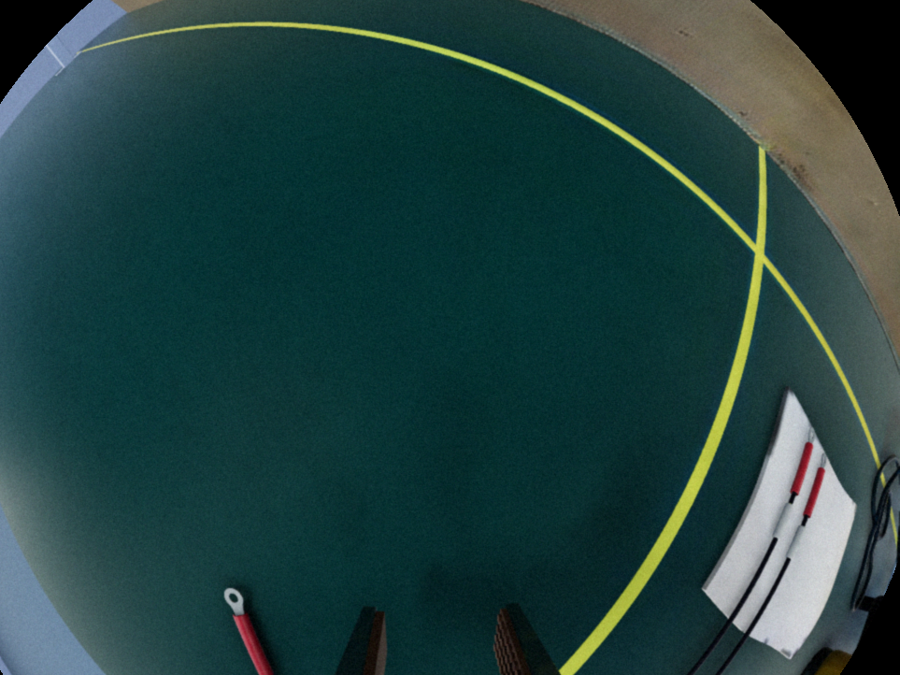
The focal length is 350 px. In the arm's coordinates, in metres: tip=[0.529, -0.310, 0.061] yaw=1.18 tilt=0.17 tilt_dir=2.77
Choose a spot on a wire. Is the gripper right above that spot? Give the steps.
Wire: at (264, 666)
Spot straight below the gripper: (437, 591)
Offset right in the picture ≈ -0.084 m
Offset up in the picture ≈ -0.050 m
Picture right, in the arm's axes = (cos(yaw), sin(yaw)) = (cos(1.18), sin(1.18)) = (0.381, 0.925)
Picture up, in the arm's axes = (-sin(yaw), cos(yaw)) = (-0.925, 0.381)
Move = offset right × picture right + offset up × picture up = -0.084 × (0.381, 0.925) + (-0.050) × (-0.925, 0.381) = (0.014, -0.097) m
New position = tip + move = (0.529, -0.310) + (0.014, -0.097) = (0.543, -0.407) m
Distance to move = √(0.014² + (-0.097)²) = 0.098 m
Lined up (within 0.02 m)? 0.098 ≥ 0.02, so no
